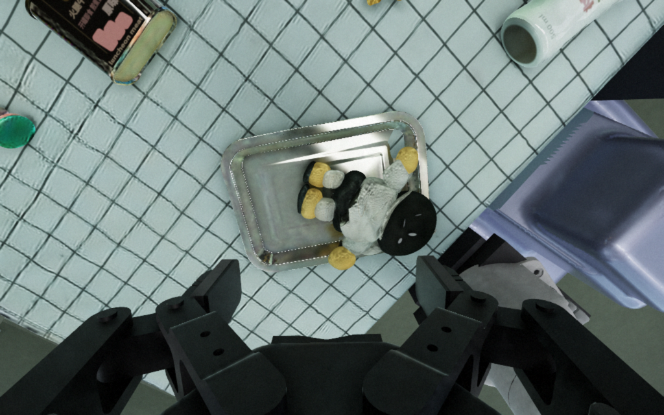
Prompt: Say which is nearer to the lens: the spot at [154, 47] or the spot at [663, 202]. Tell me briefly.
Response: The spot at [154, 47], by the look of it.

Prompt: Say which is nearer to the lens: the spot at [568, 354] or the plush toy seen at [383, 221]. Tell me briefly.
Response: The spot at [568, 354], by the look of it.

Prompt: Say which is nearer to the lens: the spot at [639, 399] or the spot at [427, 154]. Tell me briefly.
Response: The spot at [639, 399], by the look of it.

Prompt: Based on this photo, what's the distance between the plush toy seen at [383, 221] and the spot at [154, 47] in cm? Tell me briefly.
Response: ~31.5 cm

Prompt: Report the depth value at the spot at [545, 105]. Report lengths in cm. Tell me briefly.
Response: Approximately 38.0 cm.

